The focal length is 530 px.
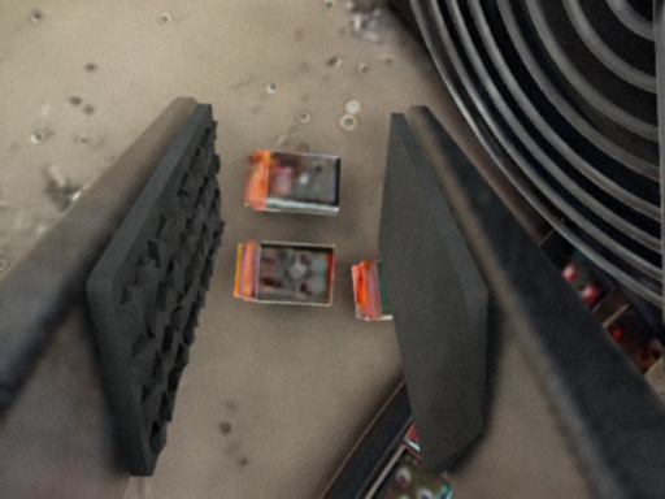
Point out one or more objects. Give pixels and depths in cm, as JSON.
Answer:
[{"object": "small rectangular block", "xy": [269, 273], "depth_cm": 10.5}, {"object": "black power cord", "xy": [388, 430], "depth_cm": 10.0}]

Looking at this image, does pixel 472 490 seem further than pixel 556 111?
No

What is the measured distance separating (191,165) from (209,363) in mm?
51

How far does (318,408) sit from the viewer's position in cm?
10.7

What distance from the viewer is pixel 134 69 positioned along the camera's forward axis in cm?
11.7

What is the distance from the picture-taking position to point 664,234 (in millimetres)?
80

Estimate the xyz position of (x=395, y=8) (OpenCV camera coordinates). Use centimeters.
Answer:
(1.5, -5.7, 12.6)

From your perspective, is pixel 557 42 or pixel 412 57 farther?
pixel 412 57

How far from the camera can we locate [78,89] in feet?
0.38

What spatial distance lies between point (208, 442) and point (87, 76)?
0.267 feet

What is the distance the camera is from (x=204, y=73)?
0.12 metres

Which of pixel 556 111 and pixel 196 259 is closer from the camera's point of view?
pixel 196 259

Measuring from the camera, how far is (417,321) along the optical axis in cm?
6.2

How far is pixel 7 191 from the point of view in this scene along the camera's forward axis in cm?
10.9

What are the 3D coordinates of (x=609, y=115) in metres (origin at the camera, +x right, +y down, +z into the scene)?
(0.041, -0.020, 0.078)

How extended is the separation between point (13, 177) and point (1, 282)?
8.2 centimetres

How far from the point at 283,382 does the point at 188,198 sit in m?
0.05

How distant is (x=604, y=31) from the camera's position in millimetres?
75
